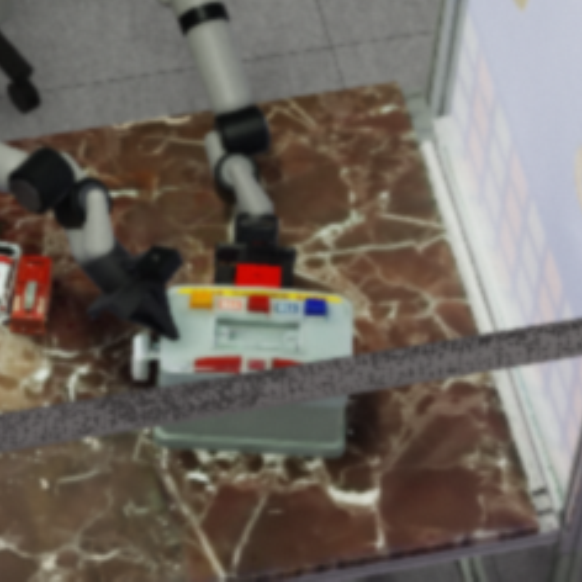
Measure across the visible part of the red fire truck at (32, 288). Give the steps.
Real size ~ 10.2 cm
Edges: (27, 334), (36, 256)
Size in pixels = sqrt((36 - 27)**2 + (334 - 256)**2) = 79 px
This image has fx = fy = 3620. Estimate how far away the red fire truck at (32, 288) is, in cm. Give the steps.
Distance = focal length * real size / size in pixels = 3620 * 10.2 / 79 = 467.4 cm
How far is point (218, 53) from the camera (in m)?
4.622
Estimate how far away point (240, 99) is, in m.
4.609
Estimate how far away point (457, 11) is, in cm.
468.5
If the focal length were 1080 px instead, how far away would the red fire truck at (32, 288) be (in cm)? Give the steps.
Distance = focal length * real size / size in pixels = 1080 * 10.2 / 79 = 139.4 cm
